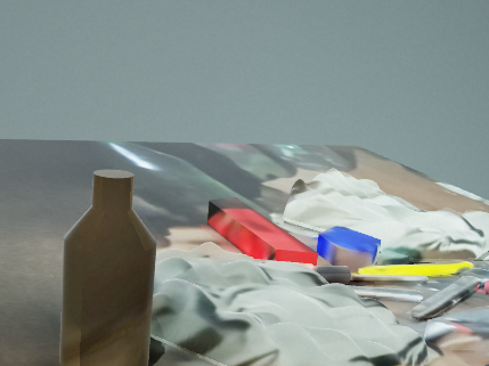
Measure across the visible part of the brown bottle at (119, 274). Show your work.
Actual span ≈ 5.5 cm
Edge pixels: (62, 273), (154, 276)
Span in pixels = √((154 - 62)² + (276 - 273)²) = 92 px
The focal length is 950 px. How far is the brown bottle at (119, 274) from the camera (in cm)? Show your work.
Depth = focal length × actual span / span in pixels = 950 × 5.5 / 92 = 56.8 cm
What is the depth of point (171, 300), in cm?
63.9
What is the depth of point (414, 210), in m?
0.953
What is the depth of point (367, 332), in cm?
60.9
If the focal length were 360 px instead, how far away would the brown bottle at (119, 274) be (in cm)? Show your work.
Depth = focal length × actual span / span in pixels = 360 × 5.5 / 92 = 21.5 cm
